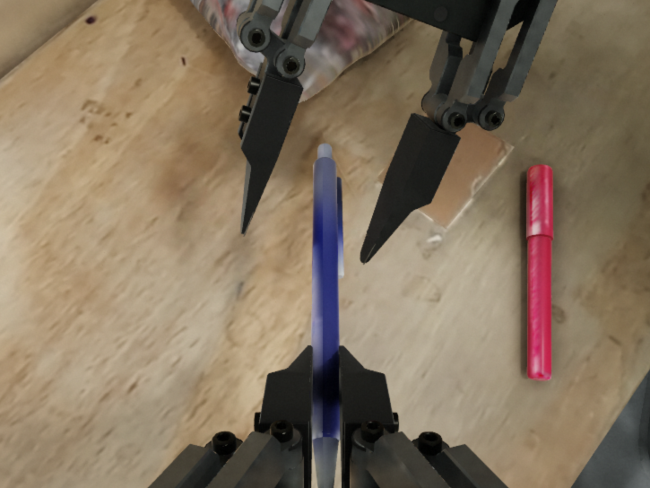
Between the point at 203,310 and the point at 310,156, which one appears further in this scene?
the point at 310,156

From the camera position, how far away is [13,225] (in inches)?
15.59

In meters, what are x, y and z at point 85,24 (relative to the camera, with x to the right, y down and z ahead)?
(-0.176, -0.161, 0.451)

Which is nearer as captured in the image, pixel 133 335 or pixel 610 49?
pixel 133 335

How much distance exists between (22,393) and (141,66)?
234 millimetres

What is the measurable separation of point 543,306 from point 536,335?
0.061 feet

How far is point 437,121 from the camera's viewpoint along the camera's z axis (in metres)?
0.215

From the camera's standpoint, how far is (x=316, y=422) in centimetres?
18.7

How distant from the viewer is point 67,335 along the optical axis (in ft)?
1.218

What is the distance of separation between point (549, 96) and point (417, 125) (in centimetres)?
25.2

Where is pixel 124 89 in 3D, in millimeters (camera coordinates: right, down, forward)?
(-142, -109, 432)

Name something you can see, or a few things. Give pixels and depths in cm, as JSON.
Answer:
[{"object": "pinkish-red marker", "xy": [534, 275], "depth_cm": 37.2}]

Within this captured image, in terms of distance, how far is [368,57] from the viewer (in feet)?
1.449

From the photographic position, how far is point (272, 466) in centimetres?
12.9

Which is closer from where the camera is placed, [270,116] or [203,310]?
[270,116]

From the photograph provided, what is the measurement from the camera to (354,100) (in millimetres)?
429

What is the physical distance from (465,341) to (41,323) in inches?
10.20

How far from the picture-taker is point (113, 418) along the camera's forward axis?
0.355 m
